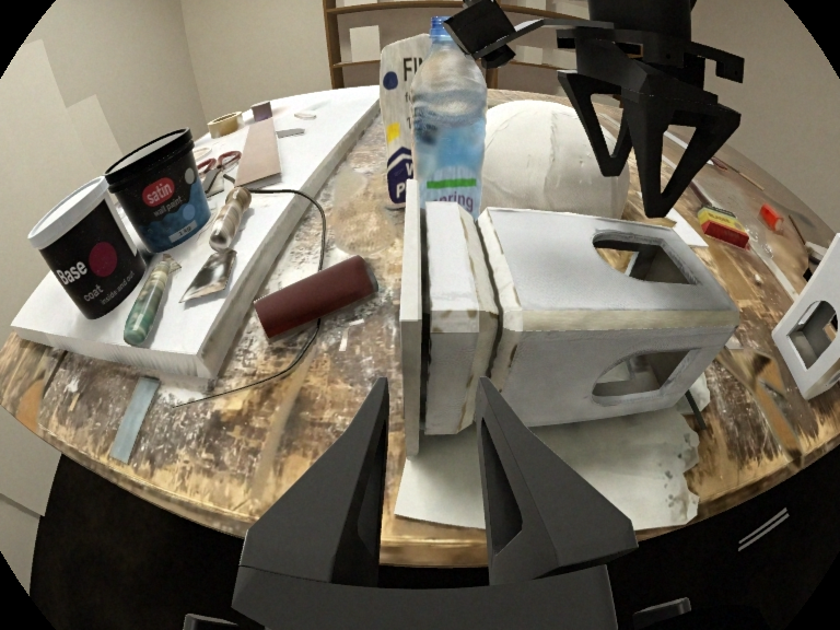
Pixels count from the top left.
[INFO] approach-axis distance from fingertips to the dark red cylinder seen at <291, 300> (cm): 13.4
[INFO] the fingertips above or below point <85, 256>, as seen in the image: below
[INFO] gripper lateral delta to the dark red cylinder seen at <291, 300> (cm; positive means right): -11.1
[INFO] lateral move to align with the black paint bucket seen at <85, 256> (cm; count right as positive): -33.4
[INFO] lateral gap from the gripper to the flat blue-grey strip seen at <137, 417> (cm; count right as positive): -25.2
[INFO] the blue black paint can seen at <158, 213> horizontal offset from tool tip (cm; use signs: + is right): -30.2
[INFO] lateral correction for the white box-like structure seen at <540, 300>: right
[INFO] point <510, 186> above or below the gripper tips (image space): above
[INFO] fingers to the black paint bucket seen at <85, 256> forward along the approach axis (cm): 11.8
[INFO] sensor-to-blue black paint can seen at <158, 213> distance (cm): 28.2
